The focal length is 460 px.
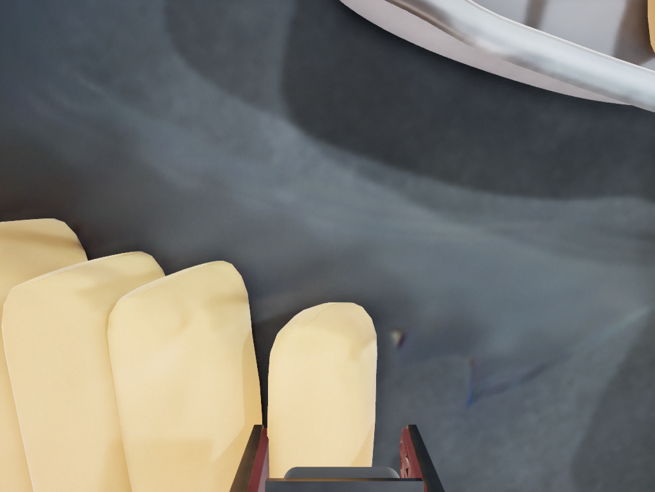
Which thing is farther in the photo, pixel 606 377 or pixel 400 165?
pixel 606 377

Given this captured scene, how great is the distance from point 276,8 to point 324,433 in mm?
156

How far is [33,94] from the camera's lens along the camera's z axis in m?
0.17

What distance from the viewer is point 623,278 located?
0.653ft

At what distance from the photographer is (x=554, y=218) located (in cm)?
19.2

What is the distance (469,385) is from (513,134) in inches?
4.34

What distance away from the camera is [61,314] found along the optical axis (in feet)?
0.46

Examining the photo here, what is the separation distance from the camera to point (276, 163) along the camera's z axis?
0.597ft

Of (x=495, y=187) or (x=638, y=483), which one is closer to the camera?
(x=495, y=187)

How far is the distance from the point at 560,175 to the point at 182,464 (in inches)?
7.15

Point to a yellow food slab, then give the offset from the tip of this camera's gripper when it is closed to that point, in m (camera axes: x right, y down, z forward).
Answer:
(312, 427), offset (-0.008, -0.015, -0.014)

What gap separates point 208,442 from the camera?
160mm

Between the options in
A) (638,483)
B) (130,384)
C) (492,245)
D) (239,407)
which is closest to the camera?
(130,384)

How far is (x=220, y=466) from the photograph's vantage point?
0.16 meters

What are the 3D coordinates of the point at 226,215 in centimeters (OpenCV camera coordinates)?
(-4.1, -1.2, 18.5)

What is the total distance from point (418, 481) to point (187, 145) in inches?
5.77

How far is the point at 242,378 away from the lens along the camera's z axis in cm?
17.5

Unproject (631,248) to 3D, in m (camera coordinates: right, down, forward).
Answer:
(0.131, 0.001, 0.197)
